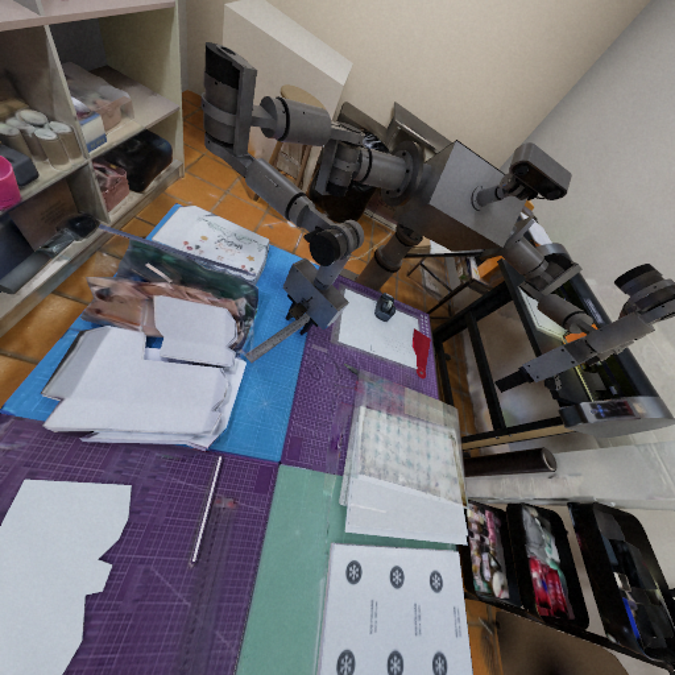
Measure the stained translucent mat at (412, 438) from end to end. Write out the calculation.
Actual span ≈ 25.8 cm
Endpoints: (398, 491), (425, 395)
Span in pixels = √((425 − 398)² + (491 − 395)²) = 100 px
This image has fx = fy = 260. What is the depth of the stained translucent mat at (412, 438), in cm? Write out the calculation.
Depth = focal length × actual span / span in pixels = 260 × 25.8 / 100 = 67.1 cm
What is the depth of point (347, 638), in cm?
43.4
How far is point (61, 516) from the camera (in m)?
0.370
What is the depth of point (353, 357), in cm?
73.7
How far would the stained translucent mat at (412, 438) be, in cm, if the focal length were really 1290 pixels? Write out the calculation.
Depth = focal length × actual span / span in pixels = 1290 × 25.8 / 100 = 332.8 cm
